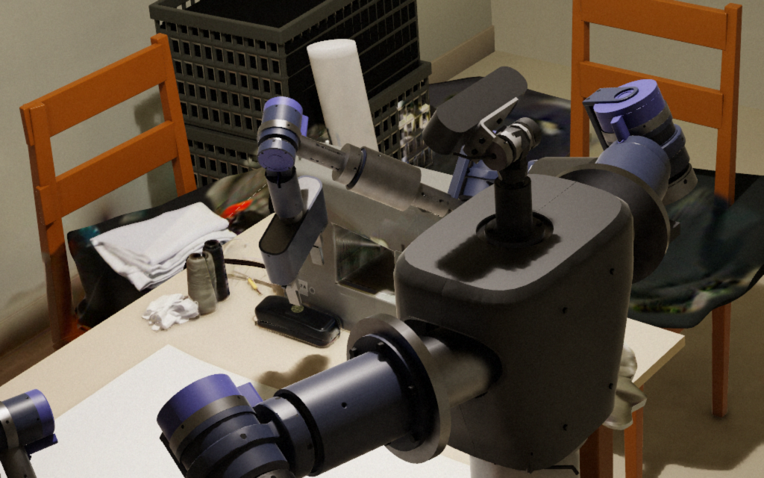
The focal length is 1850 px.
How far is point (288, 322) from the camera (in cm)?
318.6
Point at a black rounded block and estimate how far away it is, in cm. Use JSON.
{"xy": [286, 319], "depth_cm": 318.6}
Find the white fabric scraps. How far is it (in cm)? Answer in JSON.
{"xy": [175, 304], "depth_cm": 327.7}
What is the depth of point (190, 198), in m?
3.96
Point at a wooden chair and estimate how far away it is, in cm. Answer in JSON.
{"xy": [155, 151], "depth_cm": 396.2}
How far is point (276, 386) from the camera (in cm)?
306.8
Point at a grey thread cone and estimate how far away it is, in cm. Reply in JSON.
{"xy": [207, 305], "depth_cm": 327.7}
